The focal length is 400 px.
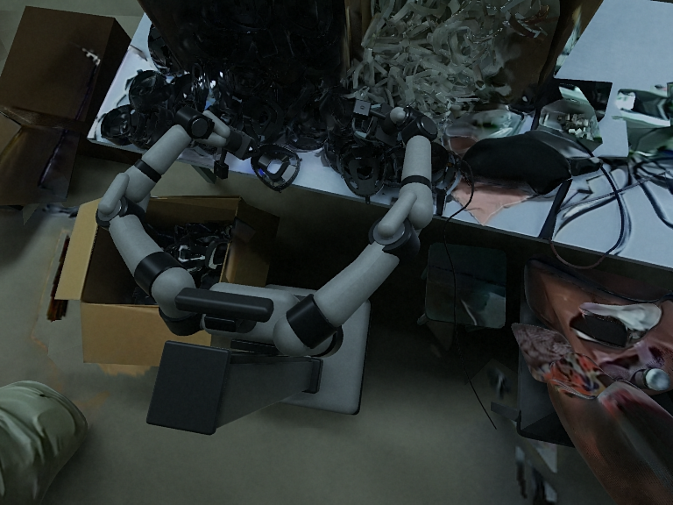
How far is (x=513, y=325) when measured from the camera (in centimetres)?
132.3

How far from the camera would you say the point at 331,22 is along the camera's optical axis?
3.322 ft

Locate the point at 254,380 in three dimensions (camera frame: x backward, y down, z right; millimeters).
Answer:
(-802, 256, -164)

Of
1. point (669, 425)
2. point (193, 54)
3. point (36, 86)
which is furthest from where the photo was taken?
point (36, 86)

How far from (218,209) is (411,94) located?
0.96m

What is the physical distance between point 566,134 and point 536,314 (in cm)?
56.9

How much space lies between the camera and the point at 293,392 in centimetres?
121.0

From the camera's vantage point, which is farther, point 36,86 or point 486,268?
point 36,86

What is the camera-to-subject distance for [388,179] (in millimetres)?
1161

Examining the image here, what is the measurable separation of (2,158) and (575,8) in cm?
239.5

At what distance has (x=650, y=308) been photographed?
45.71 inches

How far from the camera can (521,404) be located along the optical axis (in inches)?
50.78

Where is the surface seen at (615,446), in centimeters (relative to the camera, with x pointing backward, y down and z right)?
(-98.4, 47.5, 68.3)

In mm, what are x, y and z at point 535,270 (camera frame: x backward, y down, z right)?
(-1217, 54, 604)

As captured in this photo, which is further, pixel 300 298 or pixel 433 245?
pixel 300 298

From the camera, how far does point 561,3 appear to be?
1.17 meters

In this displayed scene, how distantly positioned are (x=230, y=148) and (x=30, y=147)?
1442 millimetres

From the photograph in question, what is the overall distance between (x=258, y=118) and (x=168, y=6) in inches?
14.41

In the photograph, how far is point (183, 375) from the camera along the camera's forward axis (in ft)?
2.06

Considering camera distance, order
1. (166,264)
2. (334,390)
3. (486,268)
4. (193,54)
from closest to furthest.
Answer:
1. (166,264)
2. (193,54)
3. (486,268)
4. (334,390)

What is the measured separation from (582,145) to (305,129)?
78.9cm

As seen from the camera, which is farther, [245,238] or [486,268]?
[245,238]

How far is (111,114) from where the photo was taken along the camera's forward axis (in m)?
1.30
